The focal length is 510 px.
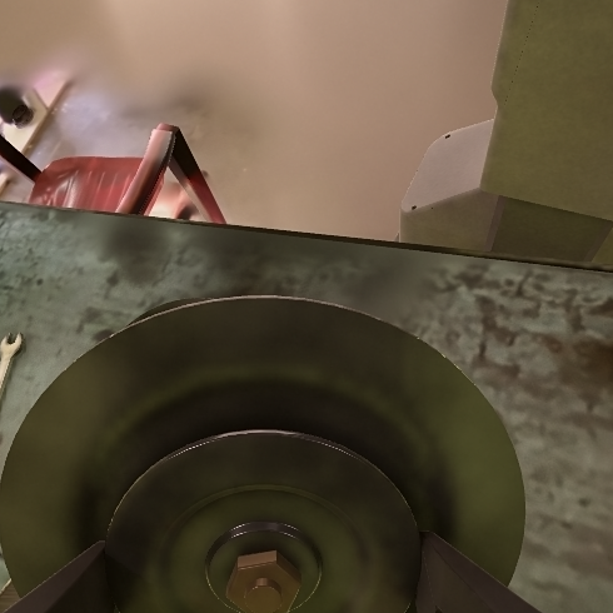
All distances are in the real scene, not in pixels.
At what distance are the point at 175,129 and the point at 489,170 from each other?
622mm

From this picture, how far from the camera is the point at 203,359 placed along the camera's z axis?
3.63 inches

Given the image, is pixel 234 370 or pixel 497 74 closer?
pixel 234 370

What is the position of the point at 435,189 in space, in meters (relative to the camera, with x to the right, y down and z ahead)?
(0.230, -0.207, 0.945)

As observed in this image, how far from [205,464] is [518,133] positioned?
0.50 meters

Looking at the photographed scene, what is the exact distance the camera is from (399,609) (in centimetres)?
10.4

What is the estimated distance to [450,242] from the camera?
96.0 centimetres

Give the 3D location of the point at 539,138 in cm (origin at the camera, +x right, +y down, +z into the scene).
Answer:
(21.5, -15.5, 49.7)

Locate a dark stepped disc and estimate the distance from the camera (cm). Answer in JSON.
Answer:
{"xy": [267, 439], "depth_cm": 9.1}

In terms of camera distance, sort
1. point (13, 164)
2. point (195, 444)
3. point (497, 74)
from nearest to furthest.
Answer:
point (195, 444), point (497, 74), point (13, 164)

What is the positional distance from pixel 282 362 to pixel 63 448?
4.6 centimetres

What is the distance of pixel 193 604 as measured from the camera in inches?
4.02

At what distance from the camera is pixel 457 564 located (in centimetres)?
8.7

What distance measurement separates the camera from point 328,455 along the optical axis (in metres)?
0.09

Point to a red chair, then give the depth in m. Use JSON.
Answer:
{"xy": [81, 183], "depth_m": 1.231}

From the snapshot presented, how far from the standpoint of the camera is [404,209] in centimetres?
96.9

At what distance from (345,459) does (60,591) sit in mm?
53

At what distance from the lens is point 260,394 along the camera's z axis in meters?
0.10

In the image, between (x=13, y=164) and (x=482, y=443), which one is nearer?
(x=482, y=443)
